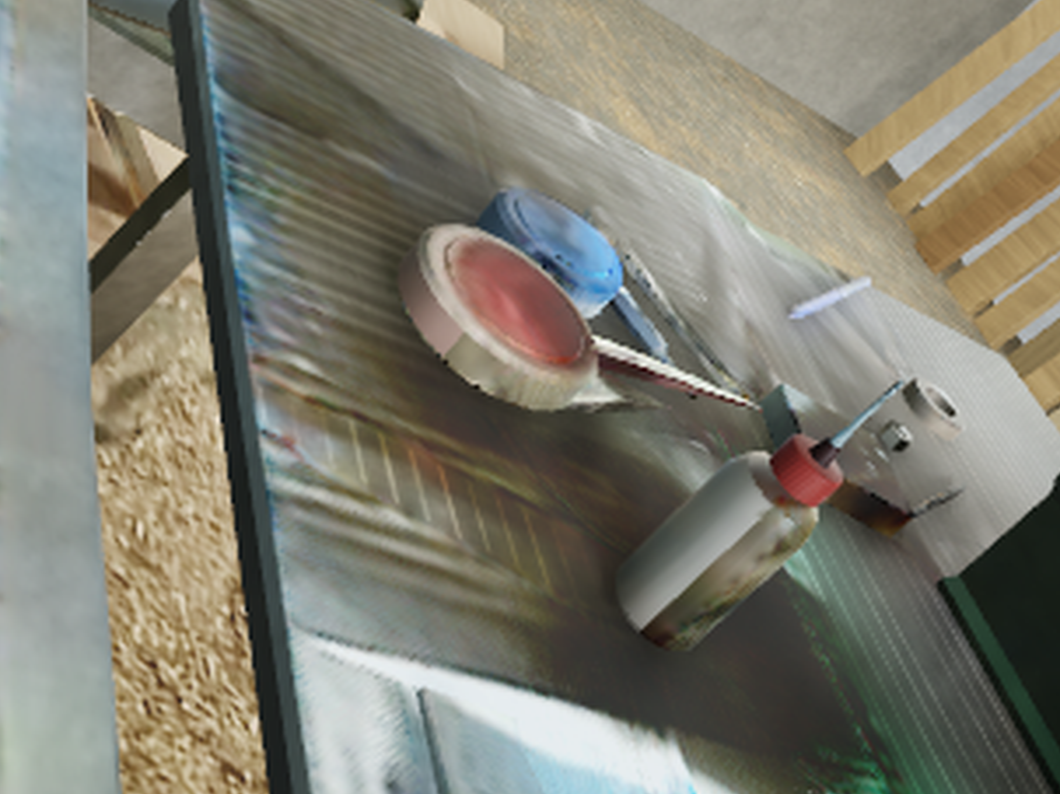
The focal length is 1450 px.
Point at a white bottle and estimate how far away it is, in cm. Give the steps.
Pixel: (746, 515)
Edge pixels: (673, 514), (751, 592)
Size in pixels = sqrt((751 - 673)**2 + (592 - 514)**2) = 110 px
Physical size ~ 3.8 cm
Depth = focal length * physical size / size in pixels = 1450 * 3.8 / 110 = 50.1 cm
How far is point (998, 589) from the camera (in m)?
0.709
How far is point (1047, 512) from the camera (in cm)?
70.1
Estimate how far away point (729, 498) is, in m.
0.506
